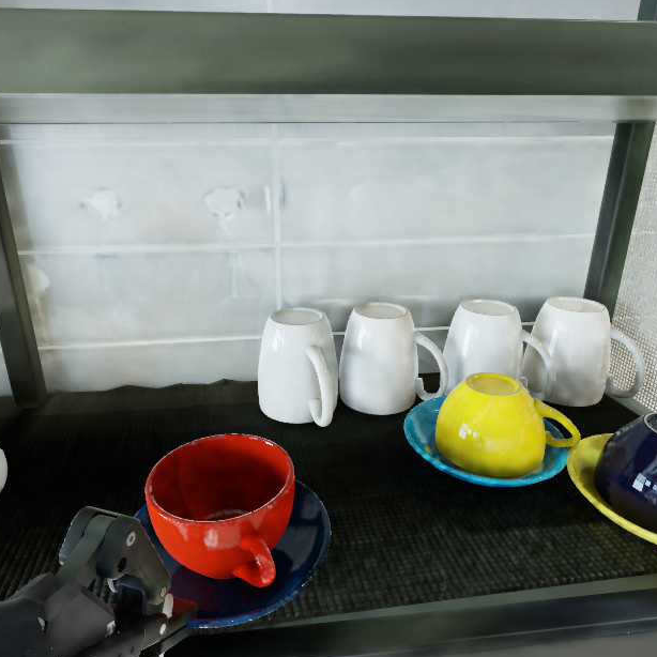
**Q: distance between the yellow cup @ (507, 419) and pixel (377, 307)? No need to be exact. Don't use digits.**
Eighteen centimetres

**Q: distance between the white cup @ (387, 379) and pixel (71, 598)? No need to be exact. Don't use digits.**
Thirty-five centimetres

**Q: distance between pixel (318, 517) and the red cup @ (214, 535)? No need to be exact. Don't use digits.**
Nine centimetres

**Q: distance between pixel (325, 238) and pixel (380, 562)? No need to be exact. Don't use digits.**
Thirty-two centimetres

